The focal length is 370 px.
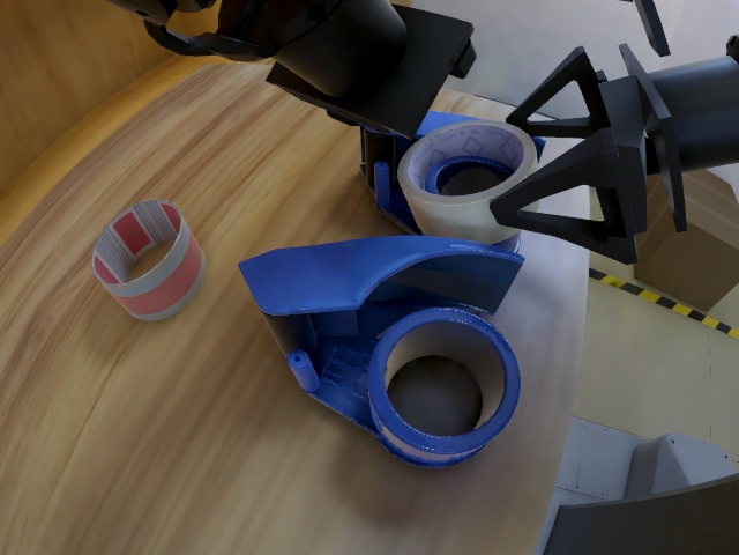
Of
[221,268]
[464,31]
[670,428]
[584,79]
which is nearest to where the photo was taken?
[464,31]

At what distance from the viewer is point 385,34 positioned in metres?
0.133

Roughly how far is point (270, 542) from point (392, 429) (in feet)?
0.323

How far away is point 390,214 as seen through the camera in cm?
27.7

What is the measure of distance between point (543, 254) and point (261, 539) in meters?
0.271

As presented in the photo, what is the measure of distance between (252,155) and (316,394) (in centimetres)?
25.1

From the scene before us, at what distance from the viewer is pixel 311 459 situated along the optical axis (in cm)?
18.4

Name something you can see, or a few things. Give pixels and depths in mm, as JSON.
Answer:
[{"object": "blue tape dispenser", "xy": [441, 280], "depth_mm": 218}, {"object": "red striped tape roll", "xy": [173, 291], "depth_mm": 226}]

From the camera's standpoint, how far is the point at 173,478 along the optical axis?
0.570ft

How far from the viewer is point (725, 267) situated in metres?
0.860

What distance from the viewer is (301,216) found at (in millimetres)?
289

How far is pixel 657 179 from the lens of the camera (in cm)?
109.9

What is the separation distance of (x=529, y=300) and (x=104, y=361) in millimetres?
310

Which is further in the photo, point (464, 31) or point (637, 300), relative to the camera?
point (637, 300)

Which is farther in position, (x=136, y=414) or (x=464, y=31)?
(x=136, y=414)

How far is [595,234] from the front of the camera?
157 millimetres

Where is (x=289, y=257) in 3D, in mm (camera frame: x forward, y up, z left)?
(183, 10, 41)

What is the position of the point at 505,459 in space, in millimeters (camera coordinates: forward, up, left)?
(180, -103, -76)
